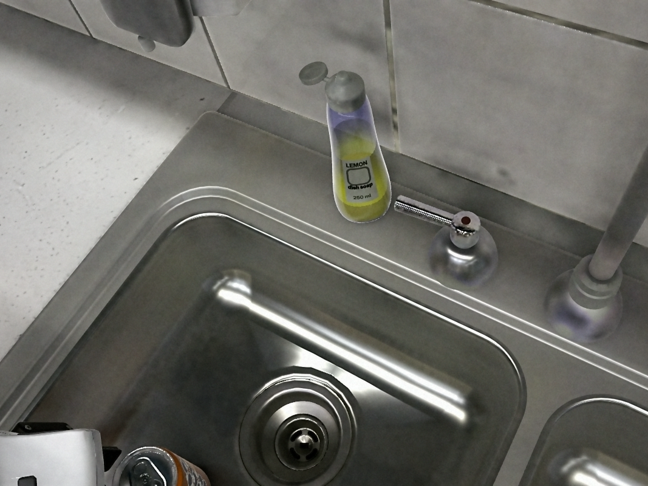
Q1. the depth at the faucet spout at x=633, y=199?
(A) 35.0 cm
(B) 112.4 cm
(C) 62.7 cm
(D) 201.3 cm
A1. (A) 35.0 cm

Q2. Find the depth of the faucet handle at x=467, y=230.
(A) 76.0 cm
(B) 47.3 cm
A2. (B) 47.3 cm

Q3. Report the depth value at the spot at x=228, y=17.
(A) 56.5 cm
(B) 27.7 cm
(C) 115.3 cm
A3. (A) 56.5 cm

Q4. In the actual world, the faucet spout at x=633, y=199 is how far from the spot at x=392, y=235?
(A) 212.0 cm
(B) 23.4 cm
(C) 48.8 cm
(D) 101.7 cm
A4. (B) 23.4 cm

